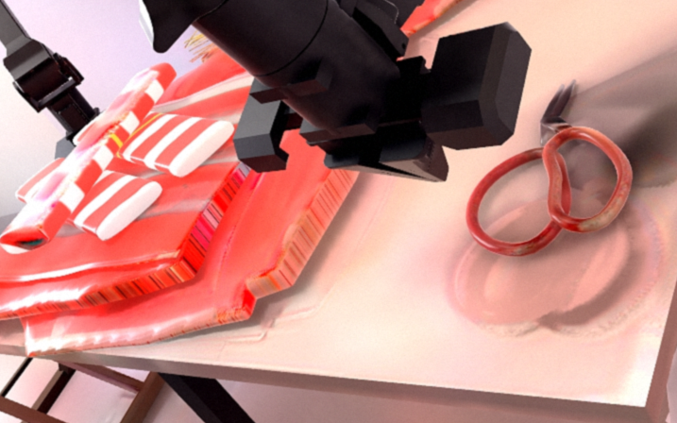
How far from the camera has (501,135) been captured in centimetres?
37.3

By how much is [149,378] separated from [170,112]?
60.9 centimetres

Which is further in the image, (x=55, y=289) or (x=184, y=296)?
(x=55, y=289)

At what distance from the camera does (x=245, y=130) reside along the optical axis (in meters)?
0.473

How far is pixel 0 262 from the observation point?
0.833 m

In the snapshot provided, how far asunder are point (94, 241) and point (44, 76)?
557mm

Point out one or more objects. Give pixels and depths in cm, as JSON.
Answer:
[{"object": "red-handled scissors", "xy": [559, 189], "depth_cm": 49.8}]

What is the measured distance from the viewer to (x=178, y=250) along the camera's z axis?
2.074ft

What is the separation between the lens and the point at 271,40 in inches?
14.21

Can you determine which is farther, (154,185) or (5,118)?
(5,118)

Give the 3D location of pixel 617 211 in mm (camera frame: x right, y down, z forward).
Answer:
(169, 0, 464)

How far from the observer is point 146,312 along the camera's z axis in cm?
66.4

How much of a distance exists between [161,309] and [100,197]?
0.171 metres

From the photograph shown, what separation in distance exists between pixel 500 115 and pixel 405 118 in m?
0.058

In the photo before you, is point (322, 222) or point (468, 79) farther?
point (322, 222)

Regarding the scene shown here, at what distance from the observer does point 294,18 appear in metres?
0.360

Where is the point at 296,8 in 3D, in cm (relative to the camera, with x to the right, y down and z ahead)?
(-1.9, -9.5, 35.9)

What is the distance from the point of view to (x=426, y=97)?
0.385 m
